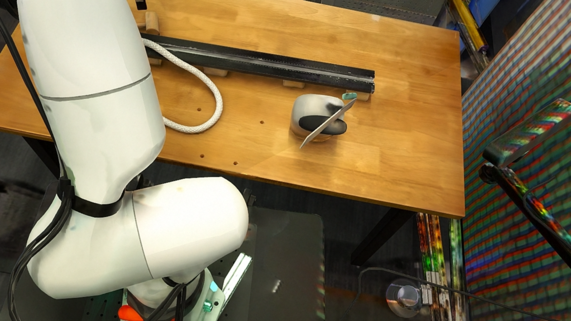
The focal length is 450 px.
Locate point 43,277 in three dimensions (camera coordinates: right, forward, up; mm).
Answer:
(-258, 479, -125)

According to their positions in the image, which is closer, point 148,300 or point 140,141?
point 140,141

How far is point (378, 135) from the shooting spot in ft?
3.757

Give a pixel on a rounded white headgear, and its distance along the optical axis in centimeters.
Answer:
(327, 117), 97.7 centimeters

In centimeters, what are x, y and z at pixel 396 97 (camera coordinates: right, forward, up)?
(29.9, 120.7, 17.0)

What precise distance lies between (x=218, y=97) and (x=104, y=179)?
0.699 m

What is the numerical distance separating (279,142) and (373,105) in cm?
27.9

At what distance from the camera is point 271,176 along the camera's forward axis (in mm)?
1060

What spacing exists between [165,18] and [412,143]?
751 millimetres

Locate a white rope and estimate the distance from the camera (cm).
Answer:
[219,109], 111.2 cm

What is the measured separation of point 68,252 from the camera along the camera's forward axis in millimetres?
474

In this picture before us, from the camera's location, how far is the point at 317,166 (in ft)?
3.564

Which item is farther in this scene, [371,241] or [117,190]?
[371,241]

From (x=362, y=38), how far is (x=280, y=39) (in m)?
0.238

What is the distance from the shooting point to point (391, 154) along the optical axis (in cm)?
112.3

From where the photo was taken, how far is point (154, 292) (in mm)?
616

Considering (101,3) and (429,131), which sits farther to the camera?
(429,131)

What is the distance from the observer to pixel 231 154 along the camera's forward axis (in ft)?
3.528

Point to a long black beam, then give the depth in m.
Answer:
(298, 74), 1.135 m

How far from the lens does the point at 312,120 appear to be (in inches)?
38.16
